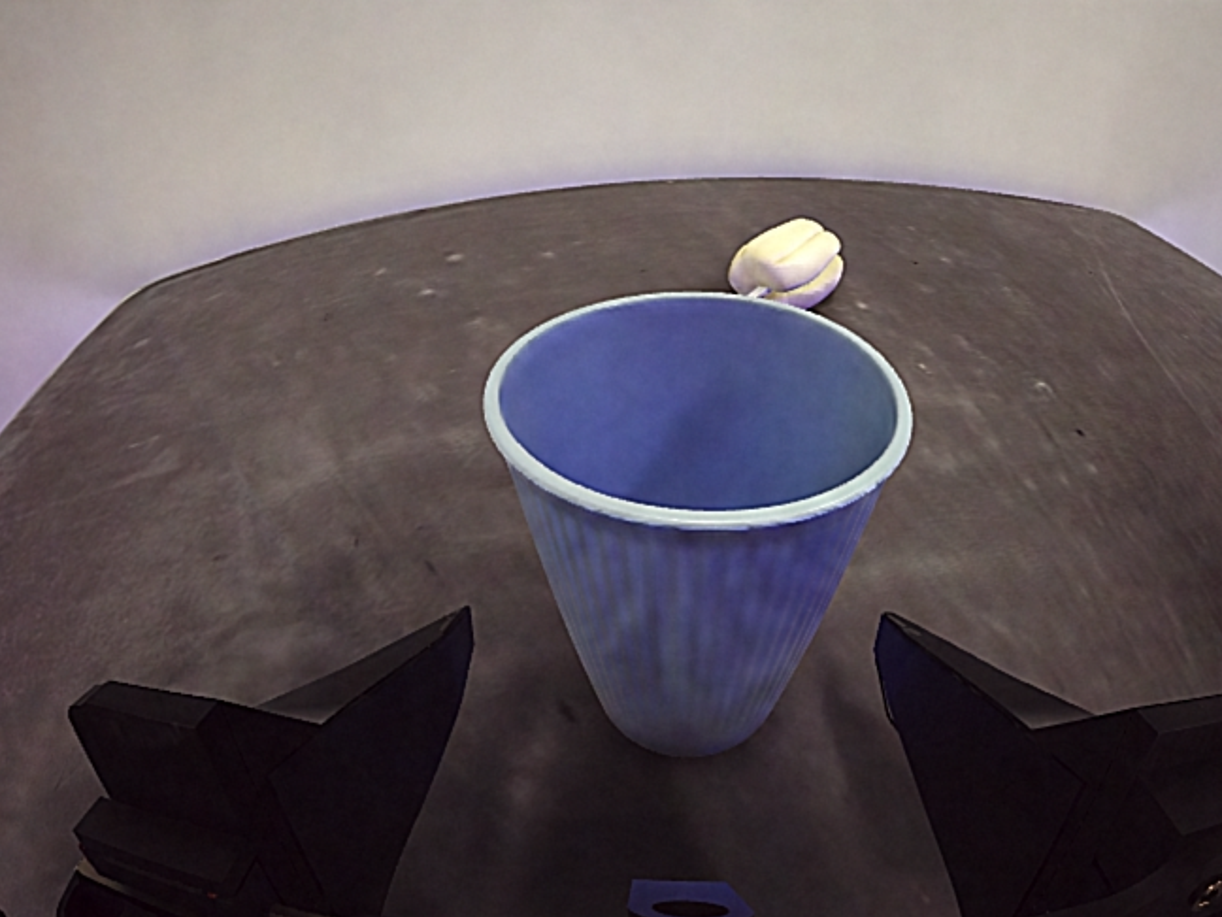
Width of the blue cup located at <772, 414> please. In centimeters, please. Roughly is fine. 7
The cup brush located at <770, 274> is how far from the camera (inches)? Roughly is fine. 14
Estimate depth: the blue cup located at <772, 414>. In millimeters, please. 162
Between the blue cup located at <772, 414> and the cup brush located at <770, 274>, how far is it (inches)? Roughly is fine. 9
